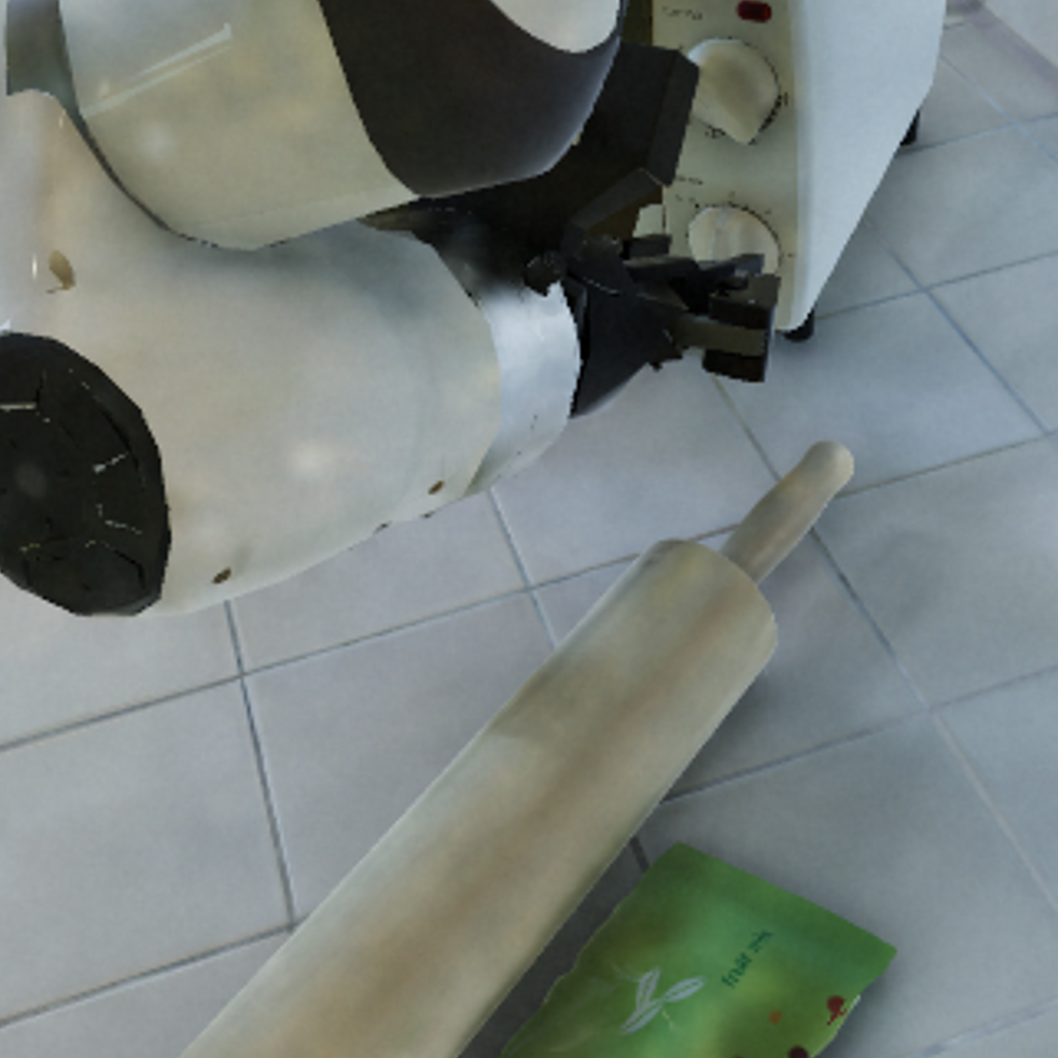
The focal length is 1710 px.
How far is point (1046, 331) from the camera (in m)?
0.758
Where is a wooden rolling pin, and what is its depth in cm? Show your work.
Position in the image: (456, 861)
Edge pixels: (451, 764), (589, 891)
Size in pixels = √((589 − 451)² + (891 − 764)²) = 188 px
True size ≈ 5.7 cm
Depth = focal length × true size / size in pixels = 1710 × 5.7 / 188 = 51.8 cm
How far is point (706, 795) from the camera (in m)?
0.572
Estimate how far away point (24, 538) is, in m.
0.390
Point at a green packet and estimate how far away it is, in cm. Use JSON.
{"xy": [700, 931], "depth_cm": 50.6}
